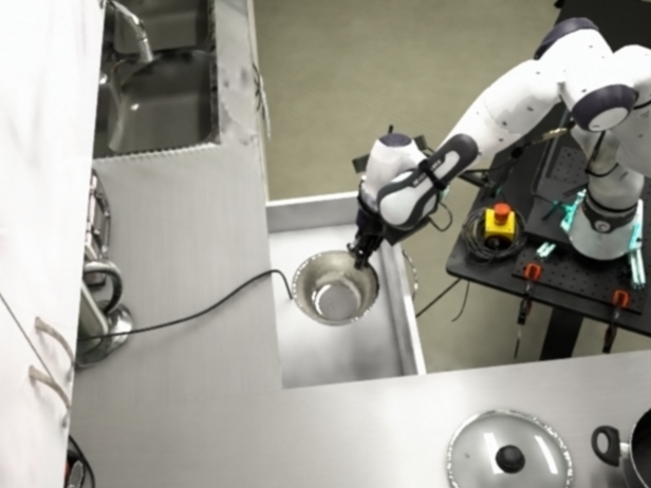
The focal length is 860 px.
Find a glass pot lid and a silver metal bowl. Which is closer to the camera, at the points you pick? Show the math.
Glass pot lid: at (478, 454), depth ≈ 175.7 cm
Silver metal bowl: at (350, 297), depth ≈ 201.1 cm
Comparison: 175.7 < 201.1
Closer: glass pot lid
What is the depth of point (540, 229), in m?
2.10
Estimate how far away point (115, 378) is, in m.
1.99
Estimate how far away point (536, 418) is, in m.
1.81
